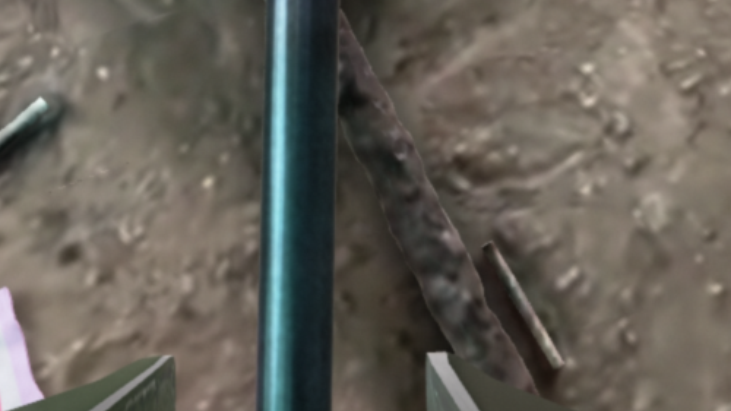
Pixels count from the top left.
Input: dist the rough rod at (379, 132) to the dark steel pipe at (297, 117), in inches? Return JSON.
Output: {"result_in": 1.2}
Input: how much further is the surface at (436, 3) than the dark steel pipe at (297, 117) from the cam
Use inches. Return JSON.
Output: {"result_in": 1.8}
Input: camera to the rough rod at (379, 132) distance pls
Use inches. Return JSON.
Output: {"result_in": 9.6}
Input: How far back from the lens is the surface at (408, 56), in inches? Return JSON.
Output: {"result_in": 10.5}
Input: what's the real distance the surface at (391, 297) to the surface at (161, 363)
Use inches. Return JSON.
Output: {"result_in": 3.5}
